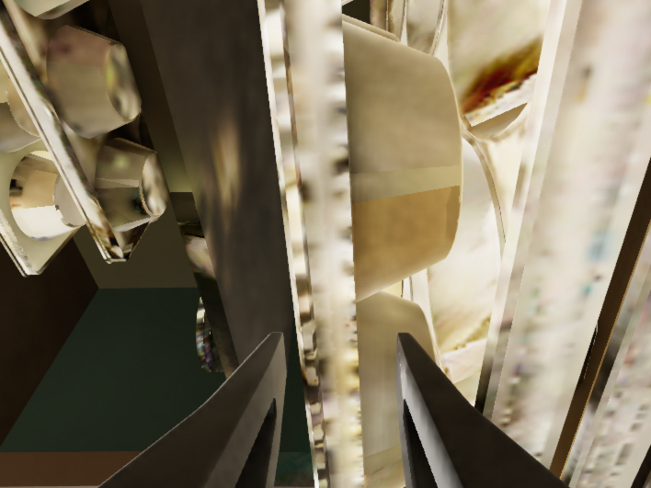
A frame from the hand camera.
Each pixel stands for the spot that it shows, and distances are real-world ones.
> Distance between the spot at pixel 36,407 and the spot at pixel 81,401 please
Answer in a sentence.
The distance from the spot at pixel 36,407 to the spot at pixel 81,401 is 84 millimeters.
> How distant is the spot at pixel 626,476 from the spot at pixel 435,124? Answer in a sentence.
As the crow flies, the spot at pixel 435,124 to the spot at pixel 626,476 is 83 millimeters.
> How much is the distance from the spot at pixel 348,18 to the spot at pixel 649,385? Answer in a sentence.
The Euclidean distance from the spot at pixel 348,18 to the spot at pixel 649,385 measures 151 millimeters.
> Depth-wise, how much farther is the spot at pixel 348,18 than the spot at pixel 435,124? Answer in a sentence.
Compared with the spot at pixel 435,124, the spot at pixel 348,18 is farther from the lens by 77 millimeters.
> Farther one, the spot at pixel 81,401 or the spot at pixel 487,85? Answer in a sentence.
Out of the spot at pixel 81,401 and the spot at pixel 487,85, the one further from the camera is the spot at pixel 81,401.
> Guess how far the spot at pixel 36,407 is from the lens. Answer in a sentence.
Measured from the camera, the spot at pixel 36,407 is 883 millimeters away.
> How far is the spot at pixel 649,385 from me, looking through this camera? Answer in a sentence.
The camera sees the spot at pixel 649,385 at a depth of 76 millimeters.
